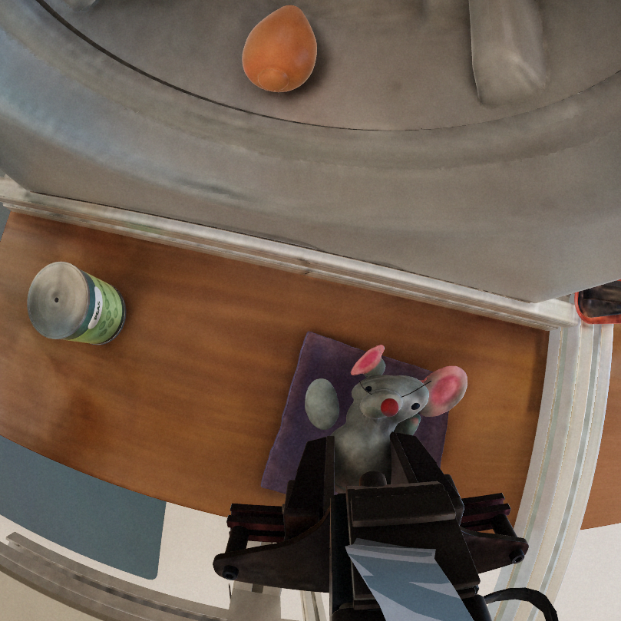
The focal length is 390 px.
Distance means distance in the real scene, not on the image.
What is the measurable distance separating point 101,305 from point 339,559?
19.3cm

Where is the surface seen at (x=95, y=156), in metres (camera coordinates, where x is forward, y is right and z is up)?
(0.149, -0.098, 0.068)

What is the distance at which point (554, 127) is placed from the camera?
0.109m

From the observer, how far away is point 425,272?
21.6cm

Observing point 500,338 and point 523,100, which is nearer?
point 523,100

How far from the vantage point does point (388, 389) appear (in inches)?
5.76

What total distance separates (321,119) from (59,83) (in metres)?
0.122

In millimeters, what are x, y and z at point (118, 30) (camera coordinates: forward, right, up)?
(126, -87, 121)

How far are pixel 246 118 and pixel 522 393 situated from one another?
0.850 ft

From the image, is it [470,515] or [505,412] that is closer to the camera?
[470,515]

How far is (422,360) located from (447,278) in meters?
0.065

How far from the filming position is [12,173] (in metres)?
0.180

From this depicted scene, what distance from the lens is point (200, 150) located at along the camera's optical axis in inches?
6.63

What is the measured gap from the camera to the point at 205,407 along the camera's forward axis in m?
0.240

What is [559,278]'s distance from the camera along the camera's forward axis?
17.1 centimetres

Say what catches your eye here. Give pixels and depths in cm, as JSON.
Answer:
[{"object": "washing machine", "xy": [447, 220], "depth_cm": 15.1}, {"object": "green can", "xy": [57, 285], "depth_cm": 18.6}]

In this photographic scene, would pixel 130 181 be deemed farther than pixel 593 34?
Yes

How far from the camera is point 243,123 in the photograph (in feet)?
0.529
